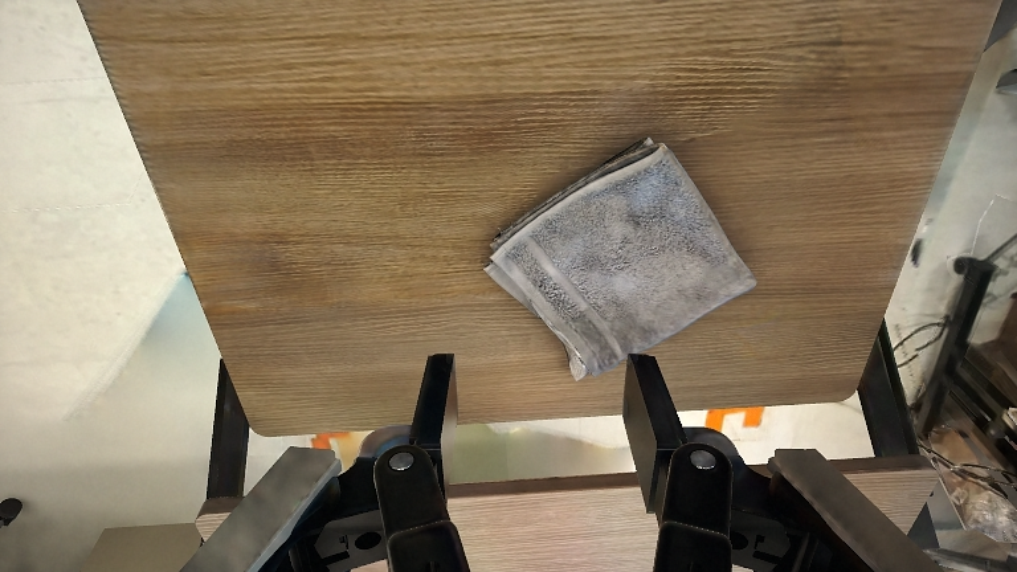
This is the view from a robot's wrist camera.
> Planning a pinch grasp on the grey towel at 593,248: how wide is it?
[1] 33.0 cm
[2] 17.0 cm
[2] 17.0 cm
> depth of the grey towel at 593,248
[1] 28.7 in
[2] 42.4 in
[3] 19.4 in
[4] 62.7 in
[3] 19.4 in
